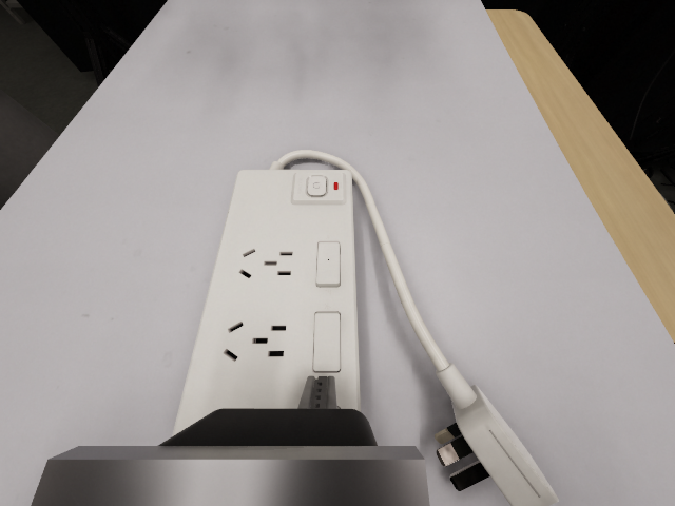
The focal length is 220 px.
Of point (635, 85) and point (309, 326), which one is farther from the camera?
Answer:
point (635, 85)
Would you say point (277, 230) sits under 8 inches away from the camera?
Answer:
yes
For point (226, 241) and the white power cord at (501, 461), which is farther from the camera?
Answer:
point (226, 241)
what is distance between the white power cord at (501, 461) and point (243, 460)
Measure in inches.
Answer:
around 4.9 inches
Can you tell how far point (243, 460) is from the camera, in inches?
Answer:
around 0.6 inches
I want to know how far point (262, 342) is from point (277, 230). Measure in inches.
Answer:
around 2.7 inches
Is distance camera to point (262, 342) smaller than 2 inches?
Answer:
no
